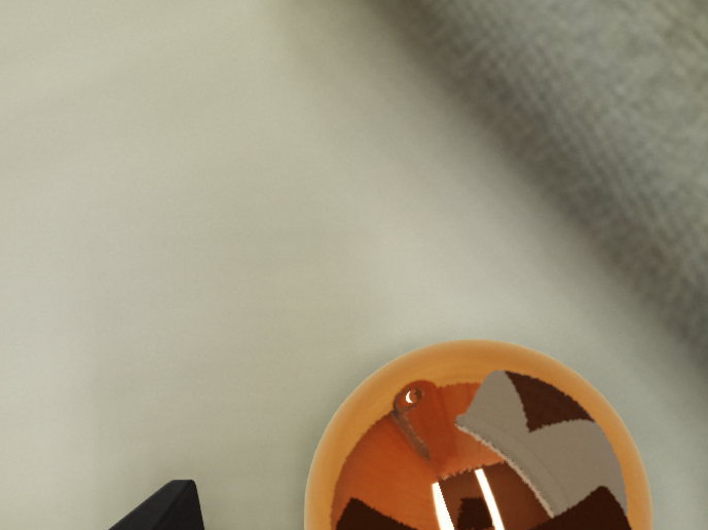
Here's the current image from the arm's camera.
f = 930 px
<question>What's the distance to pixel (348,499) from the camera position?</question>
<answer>11.2 centimeters from the camera.</answer>
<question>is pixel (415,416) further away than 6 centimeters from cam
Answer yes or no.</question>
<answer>Yes.</answer>
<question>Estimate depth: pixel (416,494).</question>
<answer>Roughly 10.7 centimeters.</answer>
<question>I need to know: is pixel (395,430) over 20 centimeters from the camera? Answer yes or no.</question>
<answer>No.</answer>
